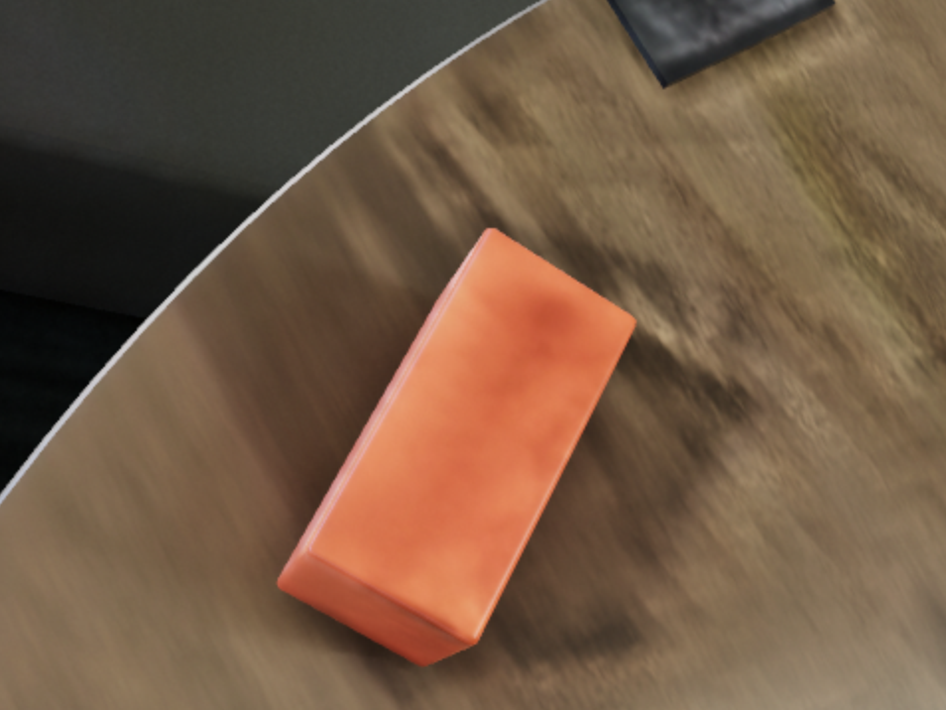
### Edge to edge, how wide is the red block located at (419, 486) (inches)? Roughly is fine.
1 inch

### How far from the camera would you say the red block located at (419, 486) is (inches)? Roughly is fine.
7 inches

